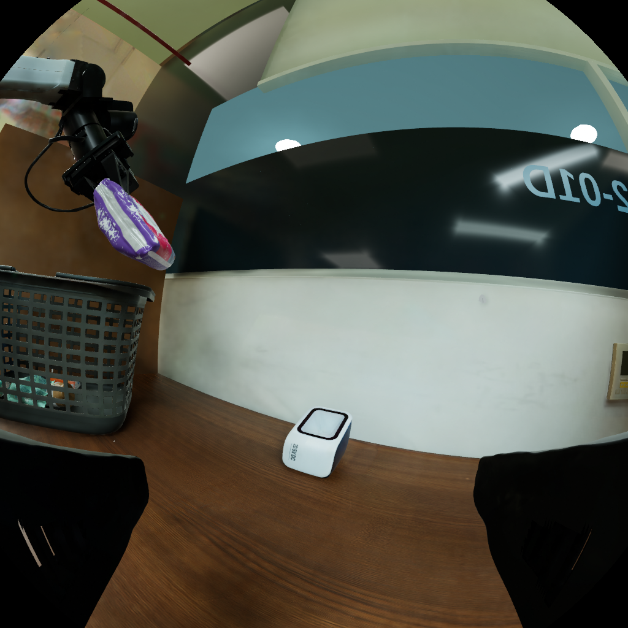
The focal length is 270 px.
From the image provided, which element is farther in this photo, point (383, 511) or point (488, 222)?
point (488, 222)

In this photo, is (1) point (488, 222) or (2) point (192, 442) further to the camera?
(1) point (488, 222)

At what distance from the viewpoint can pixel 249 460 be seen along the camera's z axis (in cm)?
40.9

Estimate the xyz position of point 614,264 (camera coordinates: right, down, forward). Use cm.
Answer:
(71.1, -11.8, 33.8)

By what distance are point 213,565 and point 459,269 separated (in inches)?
25.46

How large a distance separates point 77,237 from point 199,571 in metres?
0.901

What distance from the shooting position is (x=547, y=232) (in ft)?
1.415

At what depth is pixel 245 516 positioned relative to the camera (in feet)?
0.842

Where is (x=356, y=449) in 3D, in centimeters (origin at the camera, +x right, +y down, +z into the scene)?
(8.6, 27.8, 49.8)

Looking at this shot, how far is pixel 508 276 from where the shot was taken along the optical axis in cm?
46.8

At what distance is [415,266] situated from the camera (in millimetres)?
571

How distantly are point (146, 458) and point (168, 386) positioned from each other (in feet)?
1.548

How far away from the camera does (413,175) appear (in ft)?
1.920

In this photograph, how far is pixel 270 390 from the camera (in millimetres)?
665

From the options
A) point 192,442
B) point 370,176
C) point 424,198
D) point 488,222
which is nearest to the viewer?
point 192,442

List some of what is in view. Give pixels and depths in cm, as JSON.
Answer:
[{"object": "white barcode scanner", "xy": [310, 445], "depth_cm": 39.6}, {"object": "grey plastic basket", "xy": [94, 400], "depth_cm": 42.7}]

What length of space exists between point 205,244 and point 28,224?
2.068 ft

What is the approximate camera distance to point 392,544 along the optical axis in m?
0.218
